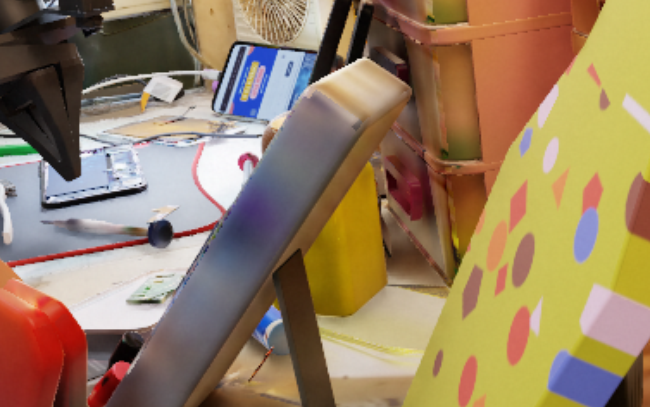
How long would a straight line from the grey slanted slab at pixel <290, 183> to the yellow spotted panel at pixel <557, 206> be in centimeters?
11.5 cm
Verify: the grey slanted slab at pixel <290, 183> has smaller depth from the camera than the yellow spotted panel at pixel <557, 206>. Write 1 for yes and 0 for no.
0
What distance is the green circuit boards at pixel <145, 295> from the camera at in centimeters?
62.3 cm
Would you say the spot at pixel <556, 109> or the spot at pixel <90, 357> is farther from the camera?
the spot at pixel <90, 357>
